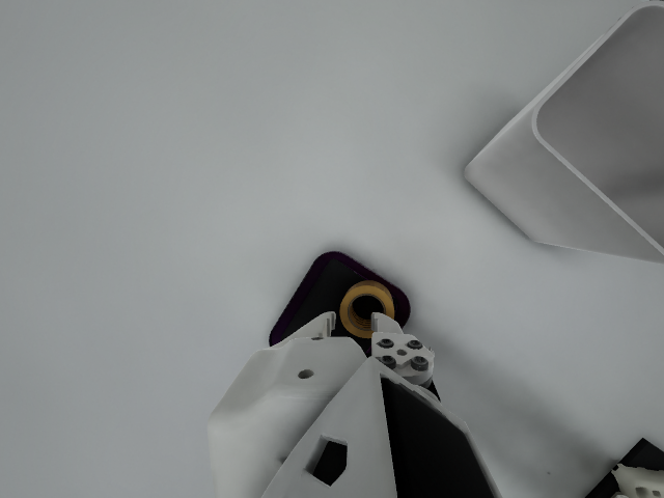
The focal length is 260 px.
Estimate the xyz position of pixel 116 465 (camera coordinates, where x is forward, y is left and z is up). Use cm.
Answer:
(28.0, 20.8, -21.5)

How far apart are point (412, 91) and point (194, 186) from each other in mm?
197

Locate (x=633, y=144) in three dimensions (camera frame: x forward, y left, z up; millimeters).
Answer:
(124, -167, 57)

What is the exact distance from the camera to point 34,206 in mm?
270

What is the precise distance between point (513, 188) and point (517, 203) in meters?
0.019

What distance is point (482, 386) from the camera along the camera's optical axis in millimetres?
202

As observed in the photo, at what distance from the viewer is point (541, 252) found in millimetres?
184

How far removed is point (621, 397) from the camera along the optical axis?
18.0 centimetres

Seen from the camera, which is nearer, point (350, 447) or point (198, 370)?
point (350, 447)

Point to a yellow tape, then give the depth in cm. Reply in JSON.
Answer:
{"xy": [347, 311], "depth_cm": 19.7}

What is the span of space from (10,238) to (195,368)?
215 mm

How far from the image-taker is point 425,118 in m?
0.193

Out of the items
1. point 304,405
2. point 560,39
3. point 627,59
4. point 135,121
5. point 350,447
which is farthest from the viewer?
point 135,121

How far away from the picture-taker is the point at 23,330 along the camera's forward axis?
286mm

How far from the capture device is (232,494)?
0.074 m

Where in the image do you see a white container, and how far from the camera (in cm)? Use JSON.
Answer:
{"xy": [577, 148], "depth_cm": 15.3}

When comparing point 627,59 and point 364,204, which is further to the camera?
point 364,204

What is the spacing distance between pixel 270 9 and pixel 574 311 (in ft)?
1.112

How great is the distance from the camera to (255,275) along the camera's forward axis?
23.3 centimetres
